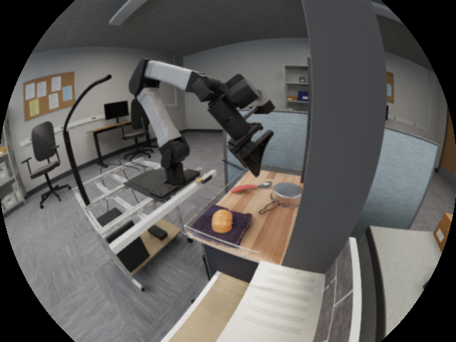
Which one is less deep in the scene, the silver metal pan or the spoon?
The silver metal pan.
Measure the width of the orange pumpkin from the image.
0.041 m.
